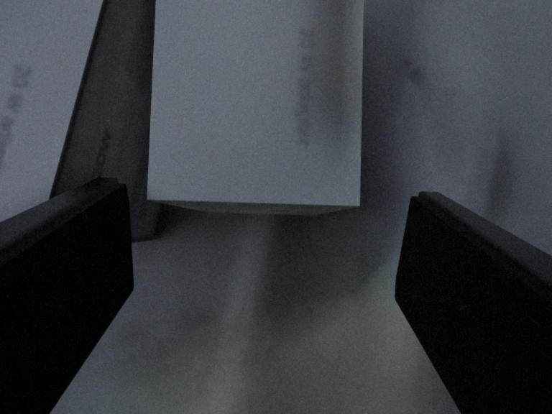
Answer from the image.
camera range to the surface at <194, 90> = 8 centimetres
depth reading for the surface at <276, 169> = 8 centimetres
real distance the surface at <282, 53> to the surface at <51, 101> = 5 centimetres
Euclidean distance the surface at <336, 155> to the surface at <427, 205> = 2 centimetres
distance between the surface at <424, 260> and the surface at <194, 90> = 6 centimetres
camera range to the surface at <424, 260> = 7 centimetres
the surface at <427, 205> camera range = 7 centimetres
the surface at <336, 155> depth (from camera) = 8 centimetres
